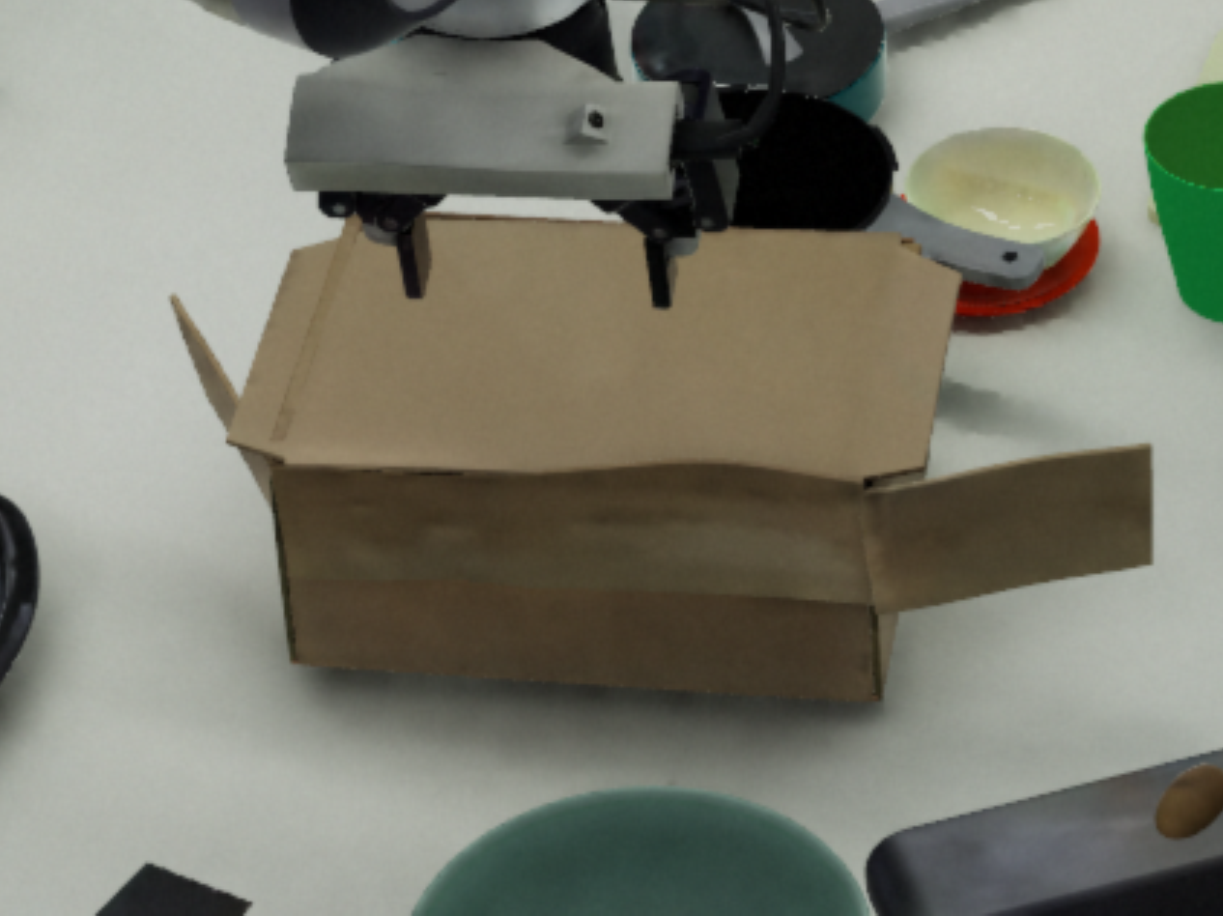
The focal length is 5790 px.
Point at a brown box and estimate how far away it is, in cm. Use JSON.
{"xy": [725, 546], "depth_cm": 220.0}
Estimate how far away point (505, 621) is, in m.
2.246
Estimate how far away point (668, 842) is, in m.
2.093
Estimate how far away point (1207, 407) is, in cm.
238.1
